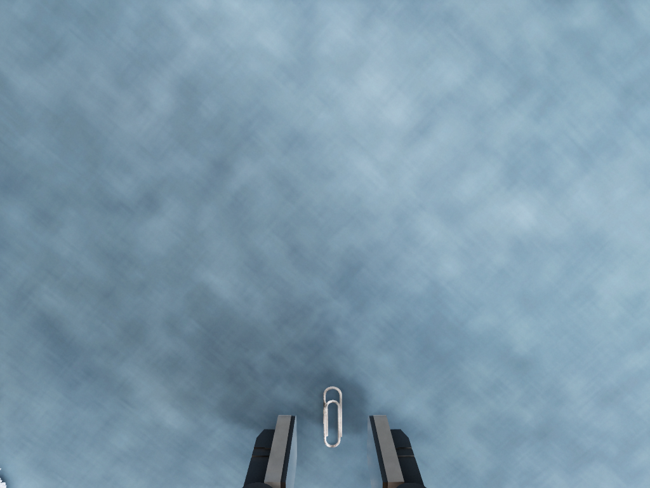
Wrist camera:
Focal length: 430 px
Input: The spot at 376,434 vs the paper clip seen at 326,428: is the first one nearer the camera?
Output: Yes
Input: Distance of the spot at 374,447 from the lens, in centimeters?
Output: 15.0 cm
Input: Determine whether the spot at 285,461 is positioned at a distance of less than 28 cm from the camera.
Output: Yes
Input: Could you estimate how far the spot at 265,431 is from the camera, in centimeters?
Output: 16.2 cm
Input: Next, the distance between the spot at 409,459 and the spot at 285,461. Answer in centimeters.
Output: 4.2 cm
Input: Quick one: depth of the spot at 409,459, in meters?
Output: 0.147 m
